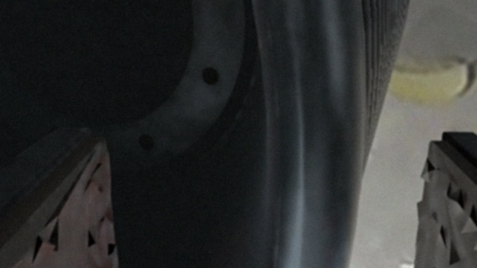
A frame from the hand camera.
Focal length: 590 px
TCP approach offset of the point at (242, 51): 20.4 cm
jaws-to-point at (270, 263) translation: right by 0.0 cm, down by 1.2 cm, forward by 1.2 cm
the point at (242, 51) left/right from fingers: left by 0.9 cm
